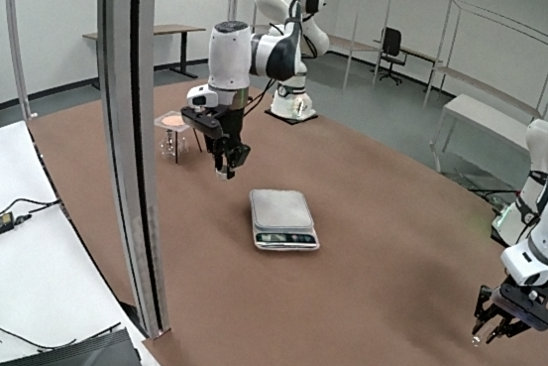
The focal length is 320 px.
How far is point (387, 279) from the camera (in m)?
0.655
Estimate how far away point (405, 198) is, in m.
0.931
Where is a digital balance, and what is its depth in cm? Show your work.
Pixel: (278, 212)
Edge pixels: (252, 220), (313, 220)
Size in pixels = 313 - 252 = 61 px
Actual size ≈ 14.8 cm
Depth = focal length × actual size / size in pixels = 320 × 14.8 / 61 = 77.6 cm
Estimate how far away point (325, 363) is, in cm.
48.9
